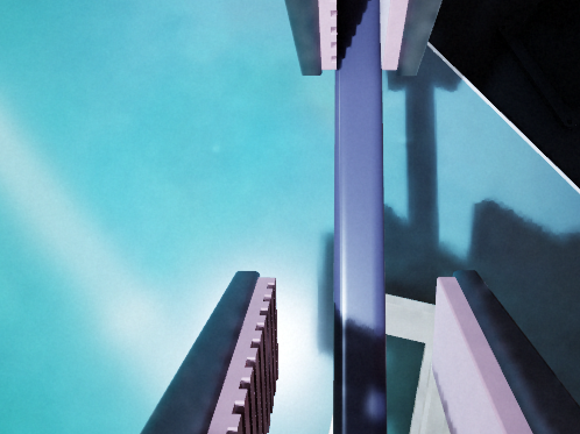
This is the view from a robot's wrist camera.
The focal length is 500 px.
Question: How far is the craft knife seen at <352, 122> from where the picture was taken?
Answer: About 9.9 cm.

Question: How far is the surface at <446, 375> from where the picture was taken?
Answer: About 8.0 cm.

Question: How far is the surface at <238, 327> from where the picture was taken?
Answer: About 7.3 cm.

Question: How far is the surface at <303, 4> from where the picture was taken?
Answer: About 8.2 cm.

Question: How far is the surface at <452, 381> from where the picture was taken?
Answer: About 7.6 cm.

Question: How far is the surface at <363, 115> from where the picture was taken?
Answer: About 9.8 cm.

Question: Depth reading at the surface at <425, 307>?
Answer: About 18.7 cm.

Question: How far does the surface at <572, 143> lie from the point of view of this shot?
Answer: About 63.5 cm.

